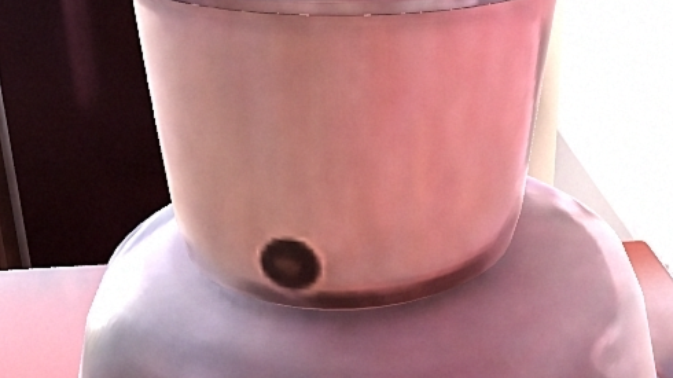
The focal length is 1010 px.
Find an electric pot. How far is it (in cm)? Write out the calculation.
Pixel: (280, 205)
Opposite edges: (159, 140), (532, 138)
Size in the image = sqrt((532 - 159)**2 + (140 - 138)**2) = 373 px
Real size ~ 15.1 cm
Distance = focal length * real size / size in the image = 1010 * 15.1 / 373 = 40.9 cm
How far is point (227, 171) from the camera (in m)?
0.382
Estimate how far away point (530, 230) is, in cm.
48.3
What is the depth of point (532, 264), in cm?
45.1
